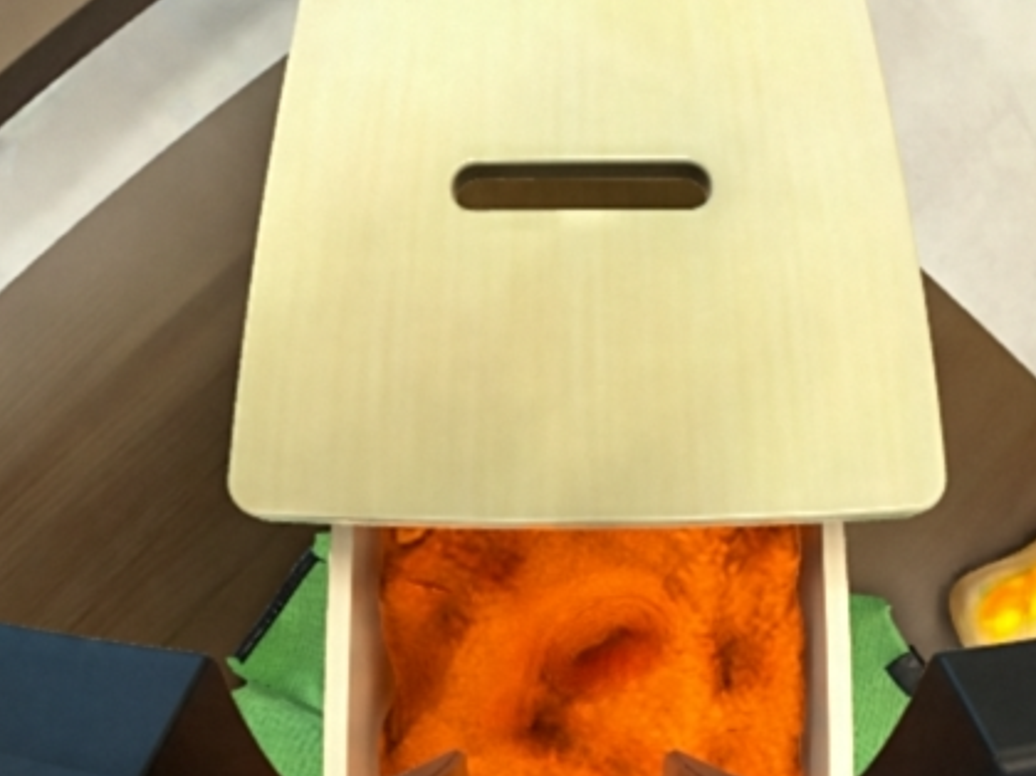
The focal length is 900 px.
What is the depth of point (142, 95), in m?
1.196
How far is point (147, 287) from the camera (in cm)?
31.2
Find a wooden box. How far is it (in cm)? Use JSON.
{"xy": [644, 231], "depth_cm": 19.2}
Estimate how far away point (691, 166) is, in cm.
20.0
